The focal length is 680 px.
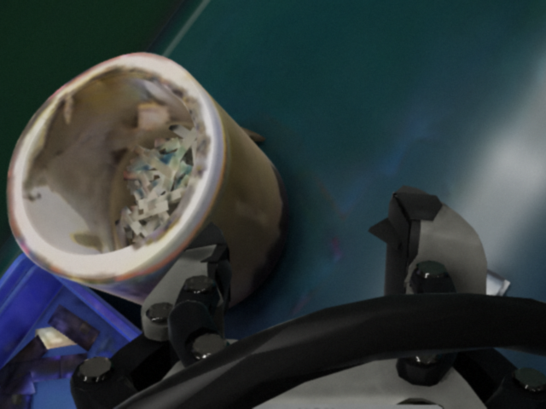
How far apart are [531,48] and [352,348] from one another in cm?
33.3

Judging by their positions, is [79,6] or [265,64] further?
[79,6]

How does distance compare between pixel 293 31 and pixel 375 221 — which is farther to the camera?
pixel 293 31

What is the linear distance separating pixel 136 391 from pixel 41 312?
0.870ft

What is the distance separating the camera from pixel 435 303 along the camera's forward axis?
68mm

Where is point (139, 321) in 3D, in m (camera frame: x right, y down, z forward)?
(-0.073, 0.064, 0.378)

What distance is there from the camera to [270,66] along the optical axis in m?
0.409

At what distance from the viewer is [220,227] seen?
0.976 feet

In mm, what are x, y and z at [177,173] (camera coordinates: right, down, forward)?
(-50, -16, 360)

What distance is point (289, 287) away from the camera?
1.164 ft

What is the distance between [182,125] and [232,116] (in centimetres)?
5.2

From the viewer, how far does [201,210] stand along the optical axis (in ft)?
0.918

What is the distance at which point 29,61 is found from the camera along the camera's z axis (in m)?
0.524

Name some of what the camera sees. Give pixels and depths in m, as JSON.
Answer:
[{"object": "cream rectangular tile", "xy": [59, 334], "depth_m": 0.380}, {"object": "thin flat strip", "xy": [159, 163], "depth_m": 0.362}]

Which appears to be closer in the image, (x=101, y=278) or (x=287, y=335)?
(x=287, y=335)

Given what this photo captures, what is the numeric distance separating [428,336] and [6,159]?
479mm

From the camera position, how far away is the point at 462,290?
6.85 inches

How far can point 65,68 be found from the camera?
1.669 ft
